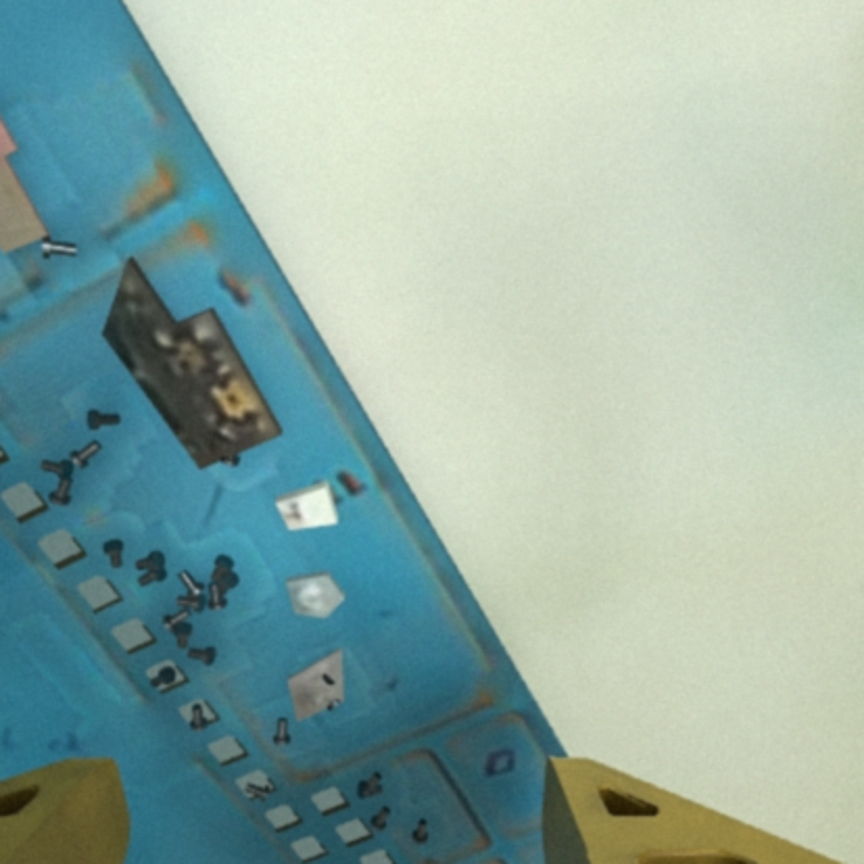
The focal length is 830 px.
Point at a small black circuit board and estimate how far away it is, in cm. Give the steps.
Position in the image: (218, 410)
Edge pixels: (123, 273), (249, 448)
Apparent span = √((249 − 123)² + (448 − 273)²) = 216 px
Actual span ≈ 2.7 cm
Distance from the camera = focal length × actual span / apparent span = 830 × 2.7 / 216 = 10.4 cm
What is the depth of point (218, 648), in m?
0.127
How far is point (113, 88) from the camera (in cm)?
9.4
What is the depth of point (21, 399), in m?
0.110
